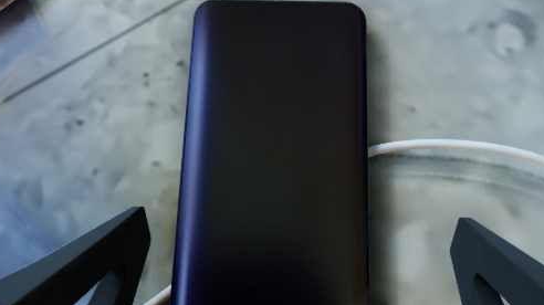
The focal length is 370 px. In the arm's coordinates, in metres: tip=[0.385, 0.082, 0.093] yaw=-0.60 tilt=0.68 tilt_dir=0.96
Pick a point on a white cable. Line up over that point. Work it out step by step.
White cable: at (382, 149)
Where the gripper would land: (300, 222)
Gap right in the image ~ 0.029 m
Gap up in the image ~ 0.026 m
Image right, in the arm's axes = (cos(yaw), sin(yaw)) = (cos(-0.60), sin(-0.60)) = (0.825, -0.565)
Image up, in the arm's axes = (-sin(yaw), cos(yaw)) = (0.565, 0.825)
Move = gap right * image right + gap up * image up = 0.029 * (0.825, -0.565) + 0.026 * (0.565, 0.825) = (0.039, 0.005) m
New position = tip + move = (0.385, 0.082) + (0.039, 0.005) = (0.424, 0.087) m
Length of the move = sqrt(0.039**2 + 0.005**2) = 0.039 m
Lined up before the move (within 0.02 m)? 0.039 >= 0.02, so no
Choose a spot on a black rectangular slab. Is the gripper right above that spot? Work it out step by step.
Black rectangular slab: at (257, 170)
Where the gripper would land: (300, 222)
Gap right in the image ~ -0.015 m
Gap up in the image ~ 0.016 m
Image right, in the arm's axes = (cos(yaw), sin(yaw)) = (cos(-0.60), sin(-0.60)) = (0.825, -0.565)
Image up, in the arm's axes = (-sin(yaw), cos(yaw)) = (0.565, 0.825)
Move = gap right * image right + gap up * image up = -0.015 * (0.825, -0.565) + 0.016 * (0.565, 0.825) = (-0.003, 0.022) m
New position = tip + move = (0.385, 0.082) + (-0.003, 0.022) = (0.382, 0.104) m
Length of the move = sqrt((-0.003)**2 + 0.022**2) = 0.022 m
Lined up (within 0.02 m)? 0.022 >= 0.02, so no
